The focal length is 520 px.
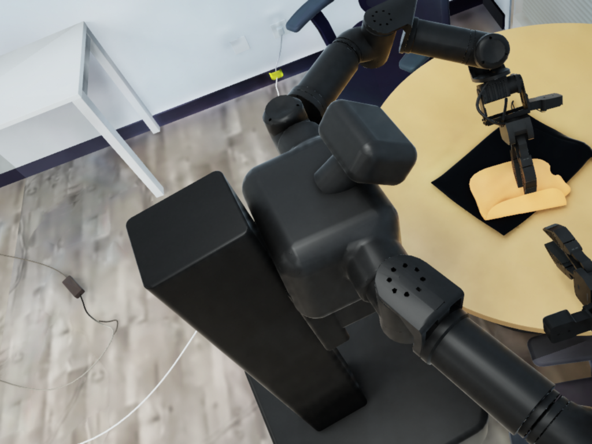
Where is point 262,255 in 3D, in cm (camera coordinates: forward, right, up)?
(82.3, -5.3, -5.3)

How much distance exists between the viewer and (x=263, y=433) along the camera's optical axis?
193.7 centimetres

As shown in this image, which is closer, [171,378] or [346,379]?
[346,379]

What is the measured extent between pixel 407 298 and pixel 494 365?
0.446 feet

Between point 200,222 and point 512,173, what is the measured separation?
35.55 inches

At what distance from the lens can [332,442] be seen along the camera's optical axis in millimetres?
1550

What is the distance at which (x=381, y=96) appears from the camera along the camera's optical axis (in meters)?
2.050

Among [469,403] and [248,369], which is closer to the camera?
[248,369]

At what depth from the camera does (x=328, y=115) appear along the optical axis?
0.827 meters

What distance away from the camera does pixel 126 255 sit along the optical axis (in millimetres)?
2600

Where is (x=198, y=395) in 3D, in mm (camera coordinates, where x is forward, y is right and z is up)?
(2092, -391, -694)

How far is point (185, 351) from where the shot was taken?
2215 millimetres

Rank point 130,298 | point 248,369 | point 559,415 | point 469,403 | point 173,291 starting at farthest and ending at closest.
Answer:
point 130,298
point 469,403
point 248,369
point 173,291
point 559,415

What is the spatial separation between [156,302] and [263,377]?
1375mm

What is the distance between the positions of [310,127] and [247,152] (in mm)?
1771

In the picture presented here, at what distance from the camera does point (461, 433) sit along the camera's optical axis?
4.807 ft

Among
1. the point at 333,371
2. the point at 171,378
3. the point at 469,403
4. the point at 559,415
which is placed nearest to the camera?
the point at 559,415

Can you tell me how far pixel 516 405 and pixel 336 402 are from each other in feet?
2.833

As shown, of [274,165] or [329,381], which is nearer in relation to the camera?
[274,165]

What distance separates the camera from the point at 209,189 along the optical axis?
0.835m

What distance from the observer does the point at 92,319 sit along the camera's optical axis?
2.447 m

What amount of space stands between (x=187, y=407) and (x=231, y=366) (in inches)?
9.25

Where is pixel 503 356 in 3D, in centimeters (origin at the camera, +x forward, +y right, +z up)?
(67.9, 27.0, -17.5)
